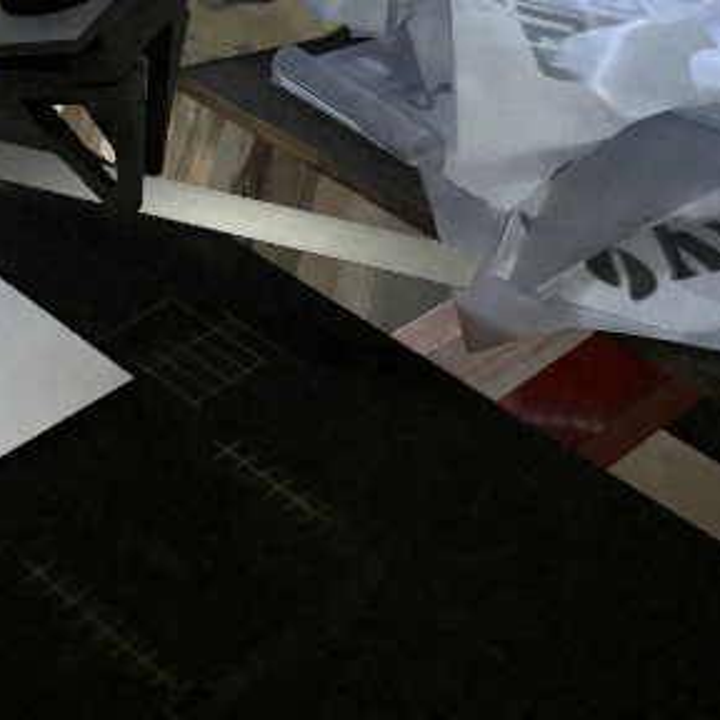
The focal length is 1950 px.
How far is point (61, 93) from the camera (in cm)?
78.3
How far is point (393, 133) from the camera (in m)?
0.935
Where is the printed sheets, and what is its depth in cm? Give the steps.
Pixel: (558, 111)
Edges: (450, 106), (676, 106)
Size in pixels = 676 - 450 = 226 px
Real size ≈ 10.4 cm
Distance = focal length × real size / size in pixels = 1950 × 10.4 / 226 = 89.7 cm
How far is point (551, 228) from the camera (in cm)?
89.4
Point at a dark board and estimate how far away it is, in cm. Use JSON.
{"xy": [351, 166], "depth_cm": 94.4}
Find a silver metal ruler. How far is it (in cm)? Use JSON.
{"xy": [161, 191], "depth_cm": 84.8}
